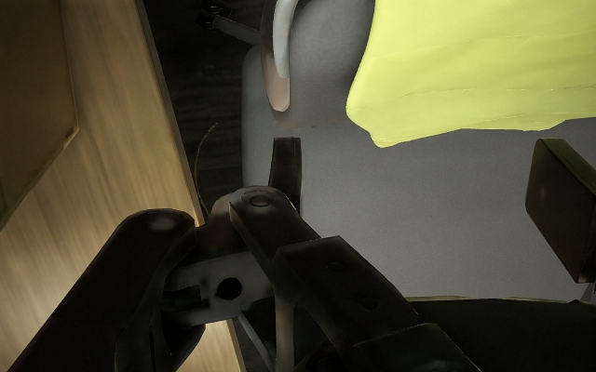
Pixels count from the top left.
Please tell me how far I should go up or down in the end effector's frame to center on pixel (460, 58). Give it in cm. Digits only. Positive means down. -0.5
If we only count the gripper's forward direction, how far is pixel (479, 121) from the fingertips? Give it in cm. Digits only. 15.7
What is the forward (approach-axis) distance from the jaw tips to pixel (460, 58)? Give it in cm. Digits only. 9.7
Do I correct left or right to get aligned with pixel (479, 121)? right
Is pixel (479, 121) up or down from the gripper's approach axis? down
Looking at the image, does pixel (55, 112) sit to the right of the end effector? No
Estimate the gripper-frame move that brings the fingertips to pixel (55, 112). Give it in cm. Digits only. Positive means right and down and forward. -24.3, 10.9, 35.9
